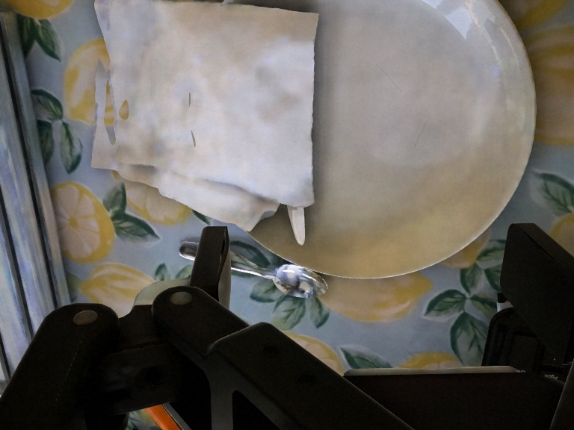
How much distance separates the camera from the white napkin at [242, 112]? Report lengths in millimetres. 366 mm.
How much distance separates the camera from the surface at [286, 364]? Report lengths in millimetres. 88 mm.
How much distance separates the camera from the surface at [100, 368]? Report lengths in millimetres. 106 mm.
How much distance separates the camera from the knife at [297, 219]? Report lengths in millimetres. 397 mm.
How much distance separates the camera from the metal utensil at [285, 278]? Report lengths in millimetres. 444 mm.
How much distance separates the camera from the surface at [331, 301]? Report lengths in millimetres. 444 mm.
i need the depth for the surface at [392, 1]
Report lengths in millimetres. 337 mm.
Estimate the distance between the camera and the surface at [306, 39]. Report lengths in millimetres. 340 mm.
